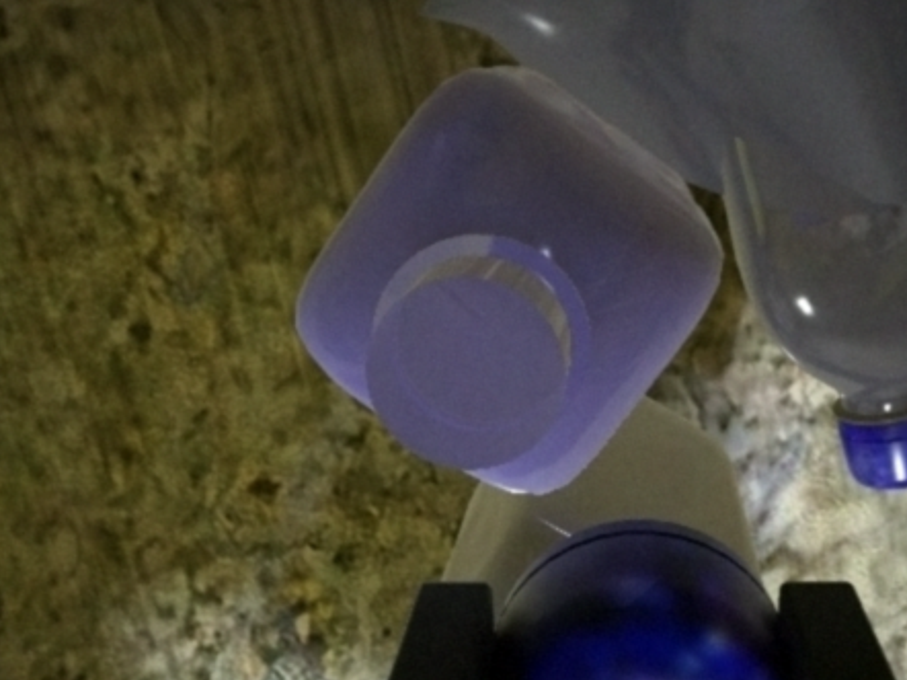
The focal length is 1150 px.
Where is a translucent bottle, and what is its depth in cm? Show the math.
Position in the image: (497, 235)
Edge pixels: (367, 181), (648, 388)
Size in the image = sqrt((648 - 367)^2 + (388 - 181)^2) = 349 px
Real size: about 5.6 cm
Distance from the camera = focal length * real size / size in the image = 1150 * 5.6 / 349 = 18.5 cm
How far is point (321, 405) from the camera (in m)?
0.336
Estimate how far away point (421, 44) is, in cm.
31.1
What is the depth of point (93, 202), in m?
0.321
